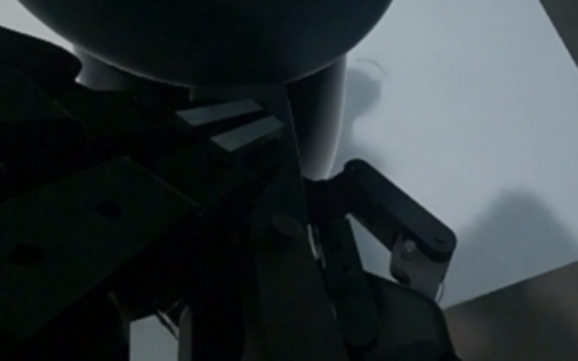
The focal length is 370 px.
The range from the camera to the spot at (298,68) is 137 mm.
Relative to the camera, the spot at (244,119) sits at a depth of 103 mm.
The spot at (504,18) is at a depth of 469 mm.
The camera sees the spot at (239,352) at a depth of 74 mm.
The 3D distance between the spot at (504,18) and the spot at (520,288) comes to 975 mm.
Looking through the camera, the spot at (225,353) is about 73 mm away.
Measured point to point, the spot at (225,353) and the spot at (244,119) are 54 mm apart.
